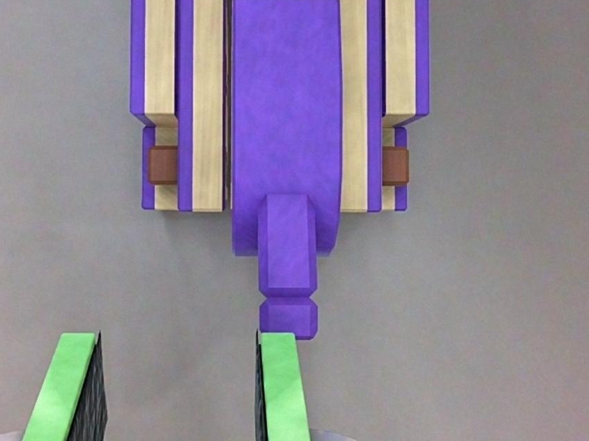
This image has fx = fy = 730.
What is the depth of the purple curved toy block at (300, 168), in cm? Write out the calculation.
Real span: about 3.1 cm
Edge pixels: (232, 168), (342, 168)
Apparent span = 342 - 232 = 110 px
Depth = focal length * real span / apparent span = 730 * 3.1 / 110 = 20.6 cm
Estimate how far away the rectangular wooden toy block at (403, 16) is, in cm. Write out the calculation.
Real span: about 1.6 cm
Edge pixels: (381, 16), (429, 16)
Apparent span = 429 - 381 = 48 px
Depth = focal length * real span / apparent span = 730 * 1.6 / 48 = 24.3 cm
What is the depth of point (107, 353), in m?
0.333
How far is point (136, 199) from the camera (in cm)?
33.6
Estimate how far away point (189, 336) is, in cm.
33.3
